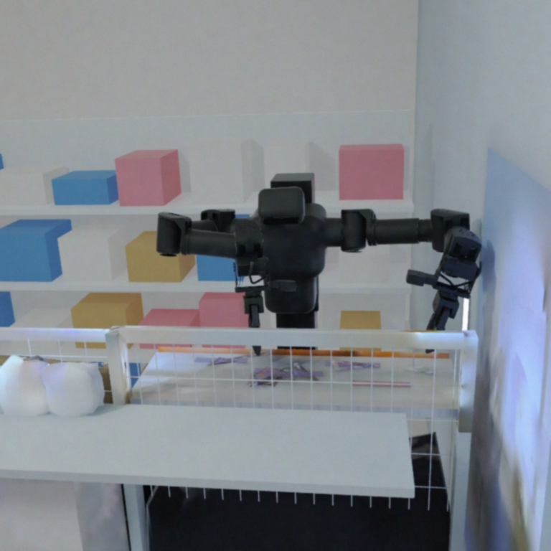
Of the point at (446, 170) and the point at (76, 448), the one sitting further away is the point at (446, 170).
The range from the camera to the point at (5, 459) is 5.0 feet.
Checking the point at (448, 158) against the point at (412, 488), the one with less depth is the point at (412, 488).
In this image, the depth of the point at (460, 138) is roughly 8.1 feet.
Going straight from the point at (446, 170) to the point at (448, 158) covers 0.3 feet.
